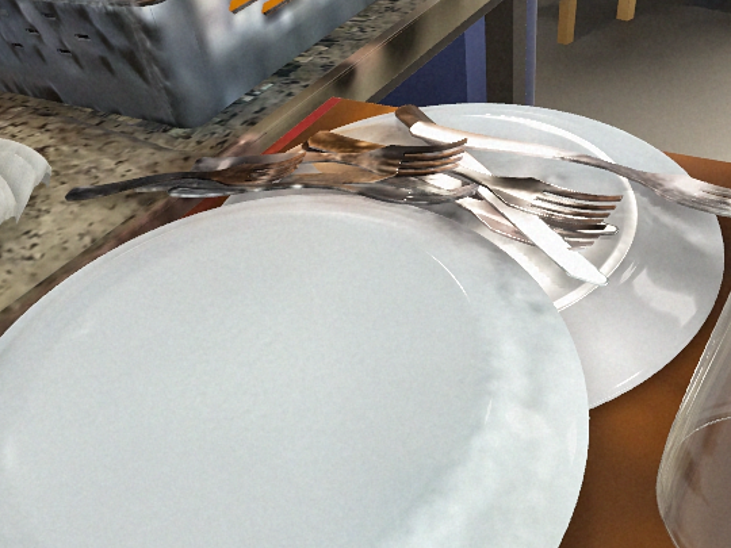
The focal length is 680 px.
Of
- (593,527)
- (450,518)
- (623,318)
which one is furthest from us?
(623,318)

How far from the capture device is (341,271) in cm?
31.1

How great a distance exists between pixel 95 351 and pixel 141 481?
0.078 m

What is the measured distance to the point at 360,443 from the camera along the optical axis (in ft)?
0.783

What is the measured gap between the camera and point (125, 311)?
0.310 metres

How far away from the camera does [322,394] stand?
0.847 ft

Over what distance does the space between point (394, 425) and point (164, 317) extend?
4.86 inches

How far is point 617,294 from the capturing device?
0.302 m

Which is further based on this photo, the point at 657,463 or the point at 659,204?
the point at 659,204

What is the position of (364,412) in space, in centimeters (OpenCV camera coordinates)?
(0.0, 5.1, 24.9)

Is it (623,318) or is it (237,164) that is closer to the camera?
(623,318)

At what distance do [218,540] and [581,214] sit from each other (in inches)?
8.40

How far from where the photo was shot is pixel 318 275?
0.311 metres

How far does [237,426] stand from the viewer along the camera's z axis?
9.89 inches

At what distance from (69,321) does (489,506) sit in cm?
20.5

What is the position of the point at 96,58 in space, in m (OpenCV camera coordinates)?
(-0.217, -0.174, 0.535)

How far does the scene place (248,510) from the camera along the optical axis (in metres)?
0.224
